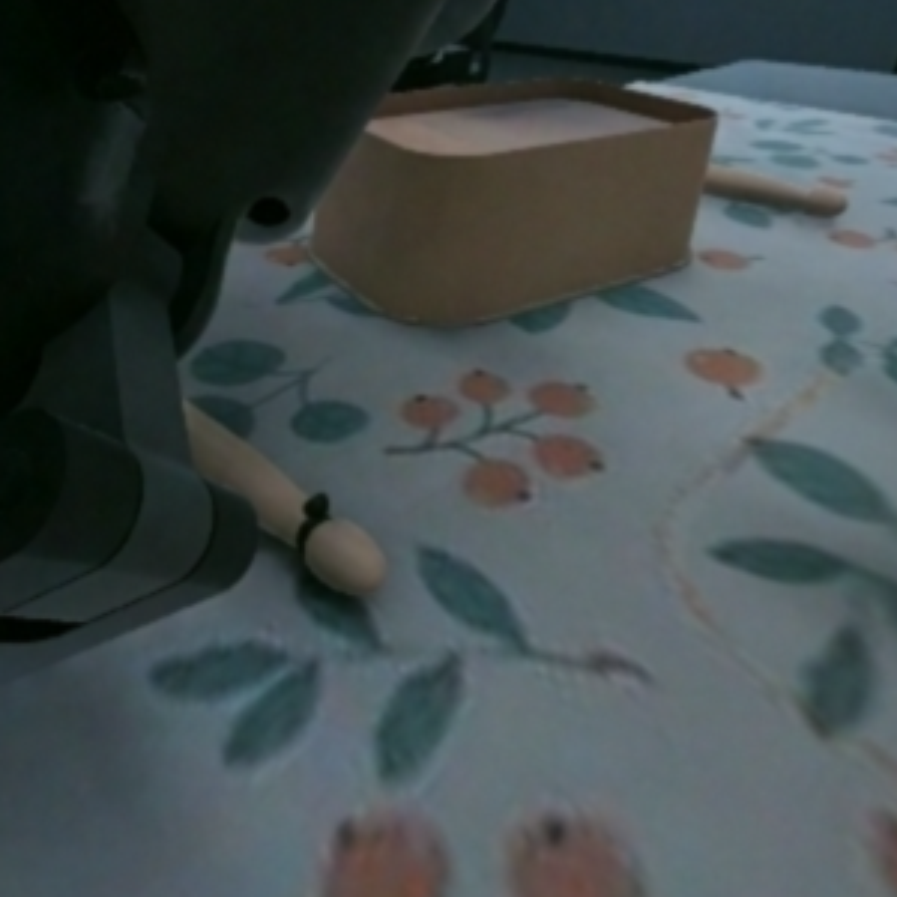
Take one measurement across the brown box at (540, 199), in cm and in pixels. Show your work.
True size ~ 16.1 cm
Edges: (314, 221), (702, 184)
Size in pixels = sqrt((702 - 314)**2 + (221 - 184)**2) = 390 px
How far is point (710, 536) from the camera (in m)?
0.15
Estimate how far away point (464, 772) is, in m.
0.11
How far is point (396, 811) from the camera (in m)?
0.10
